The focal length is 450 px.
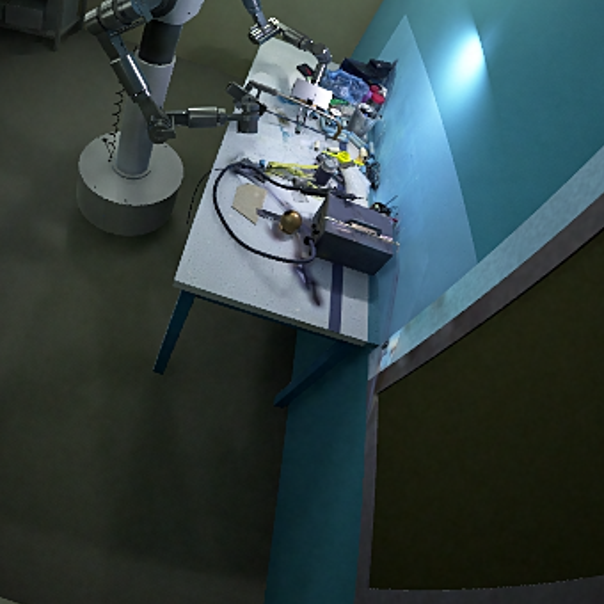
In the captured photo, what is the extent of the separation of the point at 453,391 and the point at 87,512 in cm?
131.7

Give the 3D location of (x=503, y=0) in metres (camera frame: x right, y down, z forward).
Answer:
(0.672, -0.966, 1.134)

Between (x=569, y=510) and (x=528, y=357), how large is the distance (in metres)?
0.301

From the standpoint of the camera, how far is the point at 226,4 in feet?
8.693

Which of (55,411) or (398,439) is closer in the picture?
(398,439)

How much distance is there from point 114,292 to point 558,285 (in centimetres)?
172.9

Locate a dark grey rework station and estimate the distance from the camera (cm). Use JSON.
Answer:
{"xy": [373, 258], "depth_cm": 141.7}

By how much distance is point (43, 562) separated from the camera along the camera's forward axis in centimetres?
121.8

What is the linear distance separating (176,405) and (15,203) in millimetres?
1275

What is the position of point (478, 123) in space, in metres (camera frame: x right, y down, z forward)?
(0.514, -0.506, 1.157)

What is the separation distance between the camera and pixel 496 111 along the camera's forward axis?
108.2 centimetres

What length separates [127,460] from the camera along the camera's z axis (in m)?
1.549

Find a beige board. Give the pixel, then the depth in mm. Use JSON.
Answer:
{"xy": [249, 196], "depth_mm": 1451}

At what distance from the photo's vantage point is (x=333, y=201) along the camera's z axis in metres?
1.411

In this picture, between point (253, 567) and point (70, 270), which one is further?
point (70, 270)

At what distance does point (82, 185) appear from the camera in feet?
5.928

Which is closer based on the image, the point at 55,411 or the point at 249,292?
the point at 249,292

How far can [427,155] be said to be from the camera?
1.420 meters

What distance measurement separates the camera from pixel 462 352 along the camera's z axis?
0.971 m
